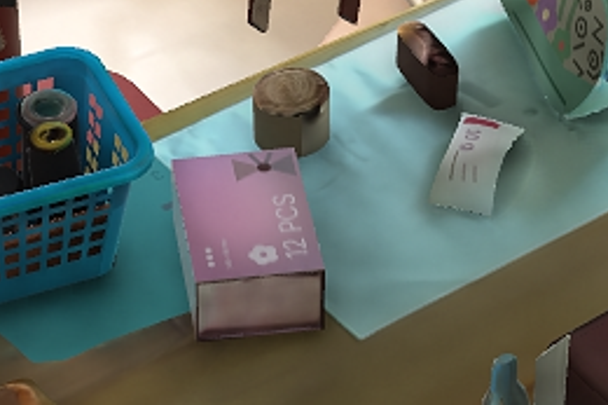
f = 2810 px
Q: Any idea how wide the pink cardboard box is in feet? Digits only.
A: 0.4
